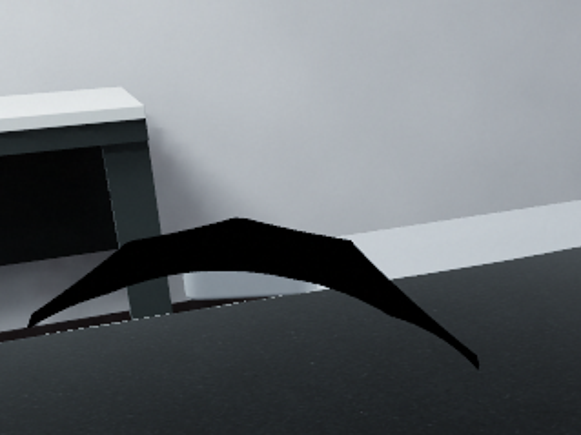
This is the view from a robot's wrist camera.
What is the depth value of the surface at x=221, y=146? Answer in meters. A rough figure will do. I'd say 2.0 m.
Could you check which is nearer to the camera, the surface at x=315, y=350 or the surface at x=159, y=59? It looks like the surface at x=315, y=350 is nearer.
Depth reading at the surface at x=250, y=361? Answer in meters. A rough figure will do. About 0.3 m from the camera.
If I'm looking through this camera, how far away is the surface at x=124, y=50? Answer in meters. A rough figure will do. It's roughly 1.9 m from the lens.
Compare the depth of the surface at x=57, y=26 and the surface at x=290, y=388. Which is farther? The surface at x=57, y=26 sits farther back.
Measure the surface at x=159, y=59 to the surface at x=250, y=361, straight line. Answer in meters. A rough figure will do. Straight line: 1.8 m.
